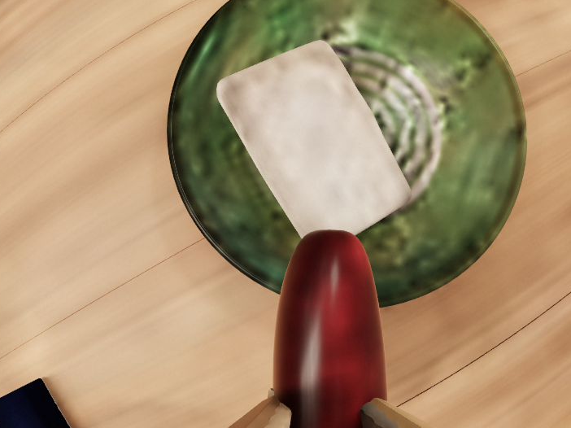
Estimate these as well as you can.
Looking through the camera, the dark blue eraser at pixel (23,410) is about 22.2 centimeters away.
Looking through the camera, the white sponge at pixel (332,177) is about 20.2 centimeters away.
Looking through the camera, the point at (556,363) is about 23.0 centimeters away.
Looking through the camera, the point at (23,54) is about 26.6 centimeters away.
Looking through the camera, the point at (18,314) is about 25.5 centimeters away.
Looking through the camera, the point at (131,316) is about 24.9 centimeters away.
